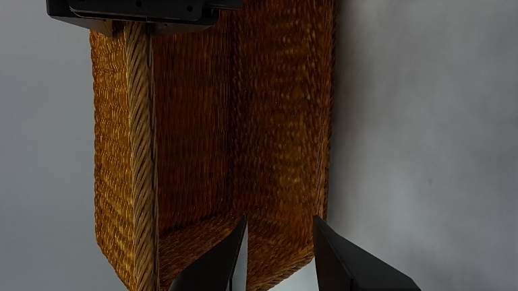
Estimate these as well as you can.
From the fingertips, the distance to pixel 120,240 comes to 11.7 cm.
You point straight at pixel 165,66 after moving 8.7 cm to the left and 9.2 cm up.
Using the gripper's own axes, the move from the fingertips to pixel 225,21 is 4.2 cm to the left, 13.5 cm up and 16.7 cm forward.
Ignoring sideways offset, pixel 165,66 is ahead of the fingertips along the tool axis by 11.8 cm.
